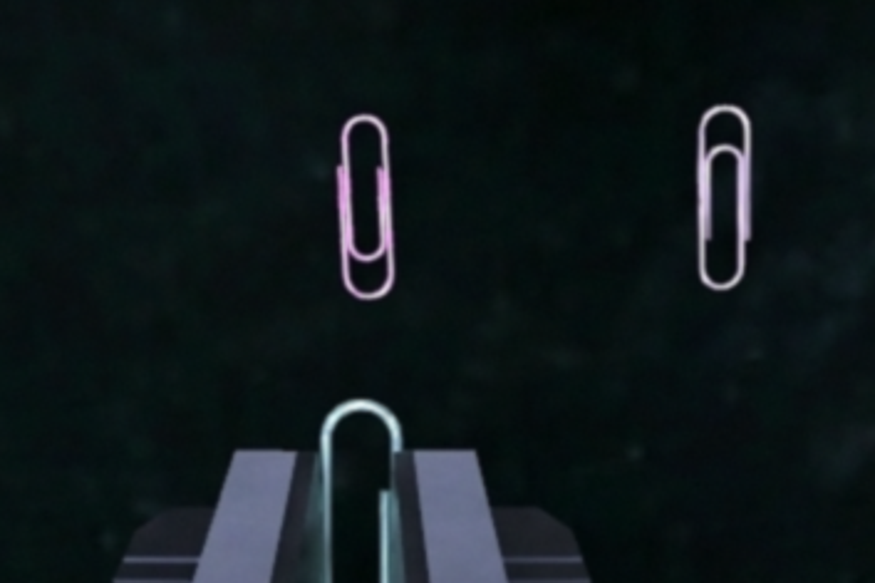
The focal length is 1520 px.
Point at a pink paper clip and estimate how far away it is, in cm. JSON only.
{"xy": [348, 212], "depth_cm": 22.7}
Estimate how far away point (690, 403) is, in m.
0.235
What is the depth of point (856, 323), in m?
0.232
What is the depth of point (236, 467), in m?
0.119
